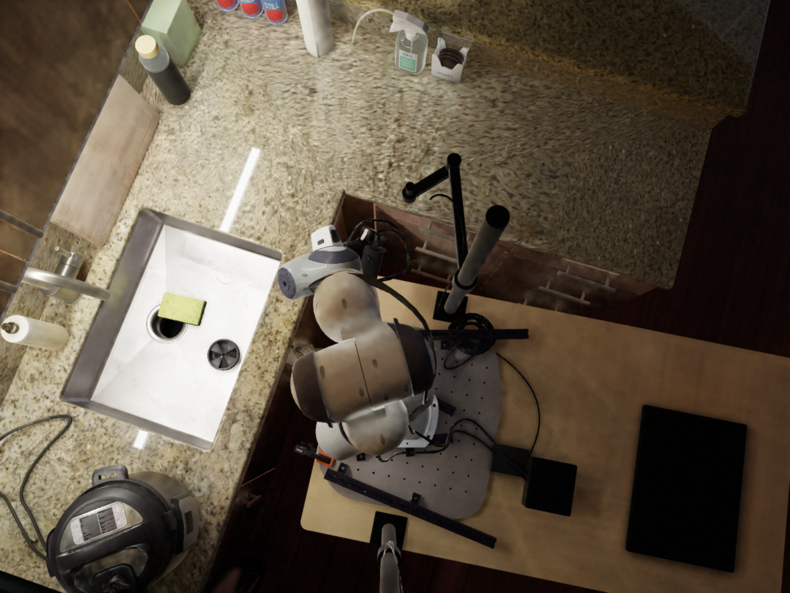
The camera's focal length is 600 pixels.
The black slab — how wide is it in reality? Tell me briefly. For the black slab, the width is 0.27 metres.
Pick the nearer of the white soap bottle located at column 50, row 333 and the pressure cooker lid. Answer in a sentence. Out of the white soap bottle located at column 50, row 333 and the pressure cooker lid, closest to the camera is the pressure cooker lid.
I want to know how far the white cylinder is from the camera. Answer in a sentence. Measured from the camera, the white cylinder is 1.52 metres away.
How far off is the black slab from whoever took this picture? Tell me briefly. The depth of the black slab is 1.52 metres.
